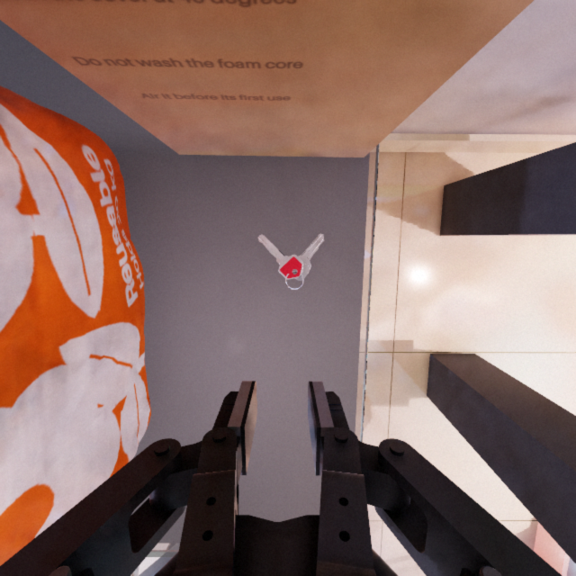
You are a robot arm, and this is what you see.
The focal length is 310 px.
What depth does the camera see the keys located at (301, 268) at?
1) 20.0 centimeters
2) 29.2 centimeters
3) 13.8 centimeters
2

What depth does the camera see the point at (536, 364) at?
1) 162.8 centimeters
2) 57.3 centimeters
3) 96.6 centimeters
3

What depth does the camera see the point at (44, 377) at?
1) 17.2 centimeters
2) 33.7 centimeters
1

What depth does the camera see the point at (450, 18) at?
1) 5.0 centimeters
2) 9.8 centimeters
2

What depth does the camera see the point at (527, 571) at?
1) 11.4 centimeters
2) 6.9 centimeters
2

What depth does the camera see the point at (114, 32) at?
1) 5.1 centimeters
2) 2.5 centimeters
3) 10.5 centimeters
3

